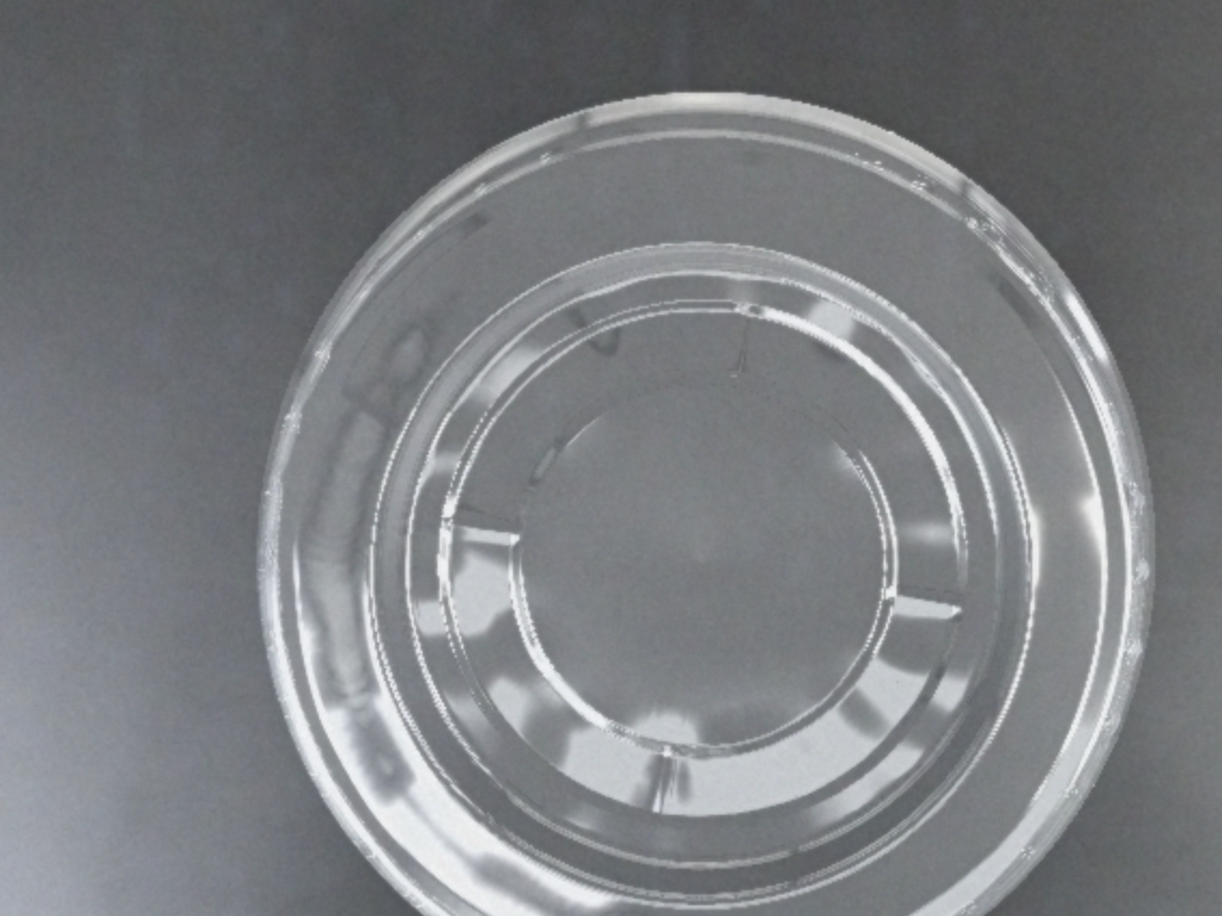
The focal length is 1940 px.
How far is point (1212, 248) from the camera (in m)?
0.102
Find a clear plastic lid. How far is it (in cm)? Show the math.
Position in the image: (710, 669)
Edge pixels: (258, 509), (1153, 509)
Span in pixels = 1153 − 258 = 895 px
Actual span ≈ 4.4 cm
Distance from the camera = focal length × actual span ÷ span in pixels = 1940 × 4.4 ÷ 895 = 9.5 cm
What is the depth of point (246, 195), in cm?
10.2
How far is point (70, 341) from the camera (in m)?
0.102
